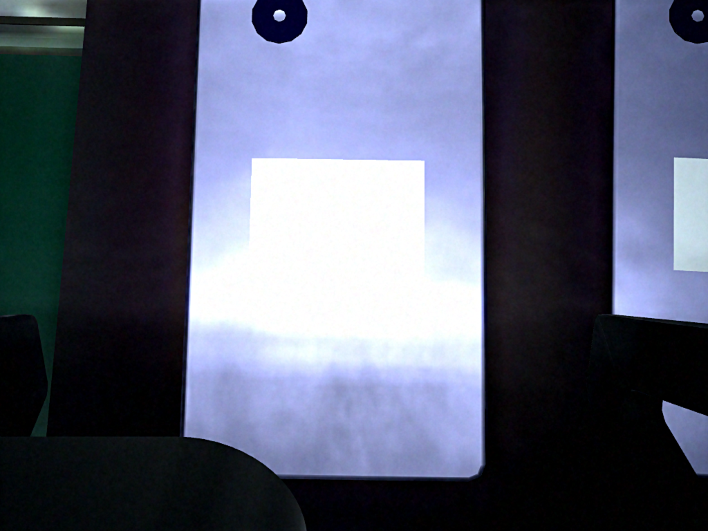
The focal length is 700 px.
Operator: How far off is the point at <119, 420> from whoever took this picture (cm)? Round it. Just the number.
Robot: 17
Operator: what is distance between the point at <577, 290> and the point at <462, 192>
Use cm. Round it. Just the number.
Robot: 4
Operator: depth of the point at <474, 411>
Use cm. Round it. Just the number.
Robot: 17
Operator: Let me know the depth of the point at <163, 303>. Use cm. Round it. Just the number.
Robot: 18
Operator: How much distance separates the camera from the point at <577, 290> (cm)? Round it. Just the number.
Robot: 18
